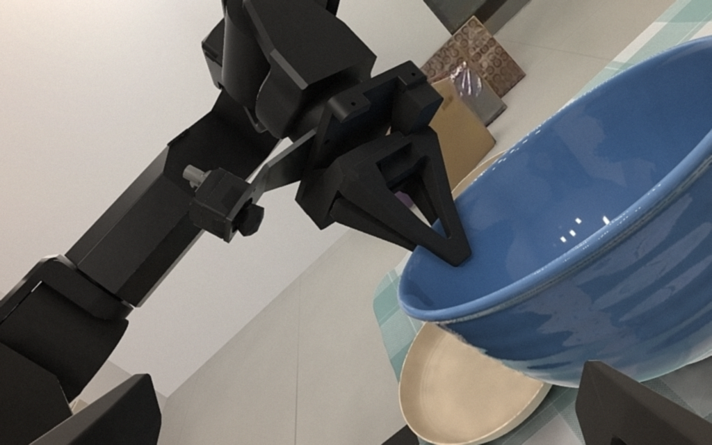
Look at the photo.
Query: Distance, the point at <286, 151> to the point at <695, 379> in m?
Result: 0.338 m.
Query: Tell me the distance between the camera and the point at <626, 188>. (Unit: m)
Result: 0.278 m.
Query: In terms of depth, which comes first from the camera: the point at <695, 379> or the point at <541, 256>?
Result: The point at <541, 256>.
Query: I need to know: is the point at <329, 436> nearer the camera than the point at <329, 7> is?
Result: Nope.
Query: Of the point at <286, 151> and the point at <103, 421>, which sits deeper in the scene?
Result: The point at <286, 151>.
